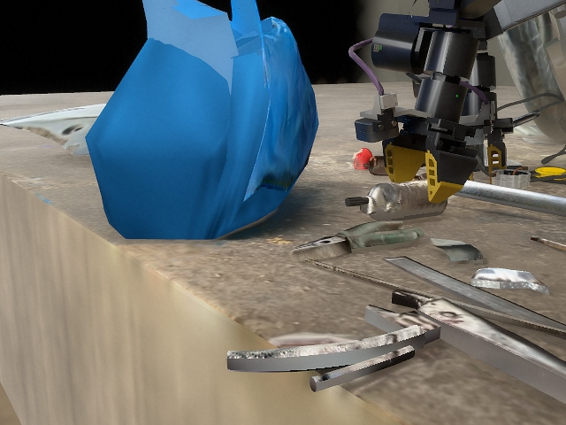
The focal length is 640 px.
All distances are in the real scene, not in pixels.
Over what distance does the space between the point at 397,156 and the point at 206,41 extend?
0.289 meters

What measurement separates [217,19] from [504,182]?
1.627 feet

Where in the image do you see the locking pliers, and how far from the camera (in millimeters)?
[520, 354], 398 millimeters

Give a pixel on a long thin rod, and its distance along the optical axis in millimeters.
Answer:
(553, 329), 464 millimeters

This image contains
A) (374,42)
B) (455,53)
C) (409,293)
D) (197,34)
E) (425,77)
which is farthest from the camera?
(425,77)

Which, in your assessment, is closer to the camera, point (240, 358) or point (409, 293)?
point (240, 358)

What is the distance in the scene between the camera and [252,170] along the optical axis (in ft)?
2.239

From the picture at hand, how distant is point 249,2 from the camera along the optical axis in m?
0.664

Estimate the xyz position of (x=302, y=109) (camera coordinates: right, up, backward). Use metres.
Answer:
(0.025, 0.134, -0.826)

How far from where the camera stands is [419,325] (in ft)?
1.504

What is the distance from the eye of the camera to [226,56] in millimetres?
684

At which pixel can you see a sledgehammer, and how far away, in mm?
(518, 197), 826 mm

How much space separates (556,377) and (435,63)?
47.4 centimetres

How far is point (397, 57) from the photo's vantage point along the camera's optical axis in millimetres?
797

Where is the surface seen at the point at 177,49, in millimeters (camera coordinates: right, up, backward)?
(-116, 180, -702)

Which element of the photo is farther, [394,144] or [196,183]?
[394,144]

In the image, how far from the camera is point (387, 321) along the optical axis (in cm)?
46.9

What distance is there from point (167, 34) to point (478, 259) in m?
0.410

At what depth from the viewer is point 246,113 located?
670 mm

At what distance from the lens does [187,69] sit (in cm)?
69.6

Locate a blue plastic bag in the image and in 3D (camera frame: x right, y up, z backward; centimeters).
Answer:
[188, 112], at (-10.3, 11.0, -69.5)
